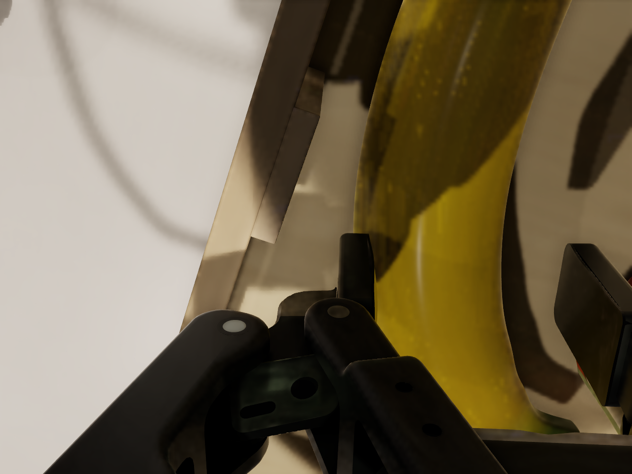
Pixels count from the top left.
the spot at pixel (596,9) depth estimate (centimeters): 17.0
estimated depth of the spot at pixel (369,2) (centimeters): 17.2
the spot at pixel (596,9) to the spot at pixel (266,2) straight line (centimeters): 8.4
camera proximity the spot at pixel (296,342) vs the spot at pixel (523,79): spot at pixel (296,342)
